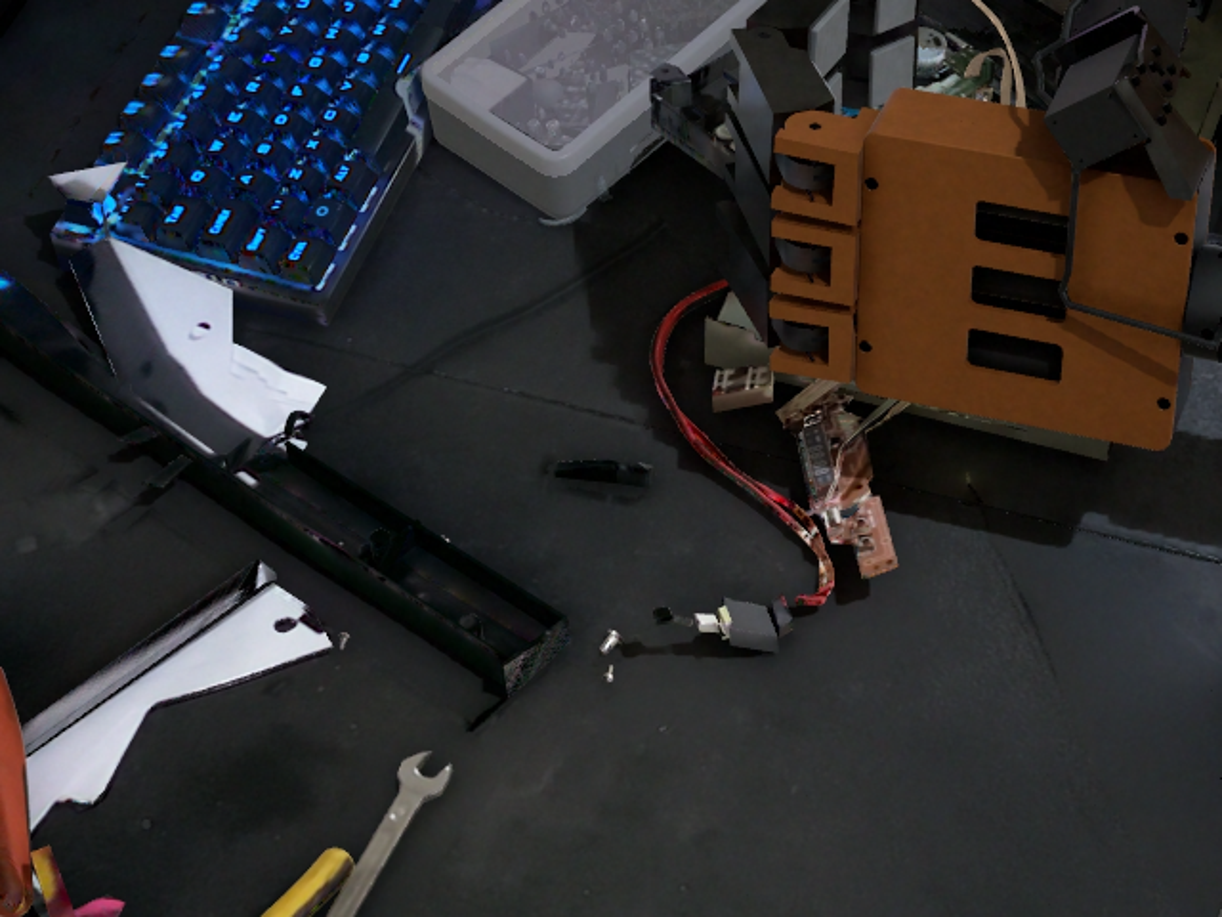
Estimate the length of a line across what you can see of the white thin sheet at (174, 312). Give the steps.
Real size ≈ 5.8 cm
Edges: (112, 369), (211, 280)
Apparent size = √((211 - 112)² + (369 - 280)²) = 133 px
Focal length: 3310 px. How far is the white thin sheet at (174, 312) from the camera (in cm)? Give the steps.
Distance from the camera = focal length × real size / apparent size = 3310 × 5.8 / 133 = 144.3 cm
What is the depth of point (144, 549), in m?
1.37
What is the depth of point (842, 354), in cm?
126.3
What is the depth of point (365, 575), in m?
1.33
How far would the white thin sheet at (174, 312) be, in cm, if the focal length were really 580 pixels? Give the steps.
Distance from the camera = focal length × real size / apparent size = 580 × 5.8 / 133 = 25.3 cm
